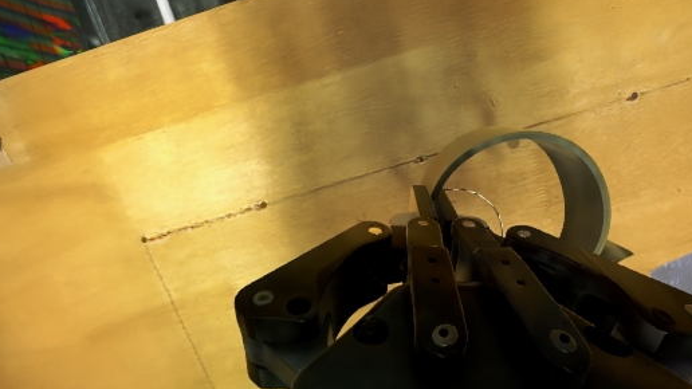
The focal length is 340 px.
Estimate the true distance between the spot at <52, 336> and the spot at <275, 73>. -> 294 mm
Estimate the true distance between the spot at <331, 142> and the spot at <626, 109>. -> 218 mm
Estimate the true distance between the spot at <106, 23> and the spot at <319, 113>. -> 1199 mm
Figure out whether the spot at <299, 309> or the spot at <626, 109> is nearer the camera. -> The spot at <299, 309>
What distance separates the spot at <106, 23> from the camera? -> 1103 mm
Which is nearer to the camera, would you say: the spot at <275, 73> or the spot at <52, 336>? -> The spot at <275, 73>
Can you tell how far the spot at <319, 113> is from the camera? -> 255 mm
